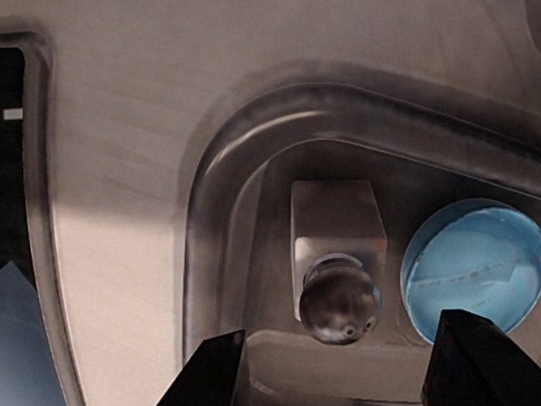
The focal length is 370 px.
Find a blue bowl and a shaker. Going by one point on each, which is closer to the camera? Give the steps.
Blue bowl: at (503, 268), depth ≈ 17.8 cm
Shaker: at (329, 293), depth ≈ 10.0 cm
Depths: 10.0 < 17.8
Closer: shaker
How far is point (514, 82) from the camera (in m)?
0.095
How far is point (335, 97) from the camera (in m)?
0.094
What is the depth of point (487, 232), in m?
0.174
